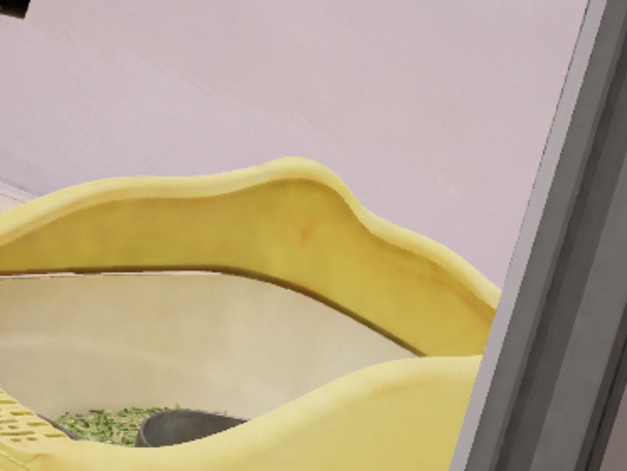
From where the picture was taken, the spot at column 328, row 234 is about 2.18 meters away.
The spot at column 365, row 105 lies at roughly 2.44 meters from the camera.
From the viewpoint of this photo, the spot at column 263, row 51 is 2.45 meters away.
The distance from the camera to the spot at column 308, row 29 is 2.44 meters.
